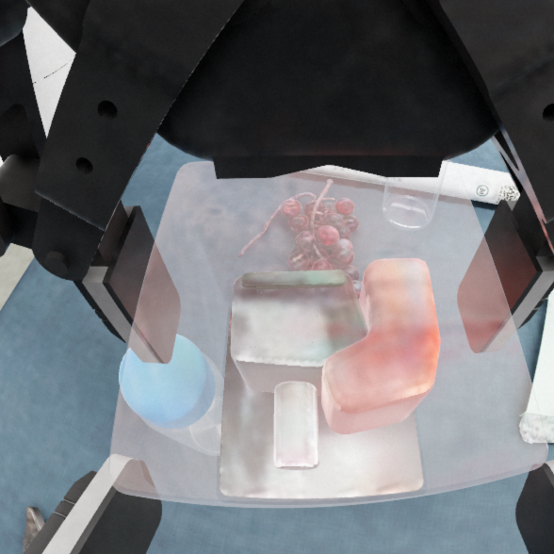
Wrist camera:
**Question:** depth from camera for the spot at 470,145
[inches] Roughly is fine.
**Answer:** 2 inches.

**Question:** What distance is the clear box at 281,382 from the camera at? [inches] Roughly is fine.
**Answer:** 3 inches.

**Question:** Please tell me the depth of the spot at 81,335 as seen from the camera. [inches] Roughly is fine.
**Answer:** 14 inches.

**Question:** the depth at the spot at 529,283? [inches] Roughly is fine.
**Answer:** 3 inches.

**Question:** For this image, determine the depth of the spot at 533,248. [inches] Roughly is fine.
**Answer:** 3 inches.

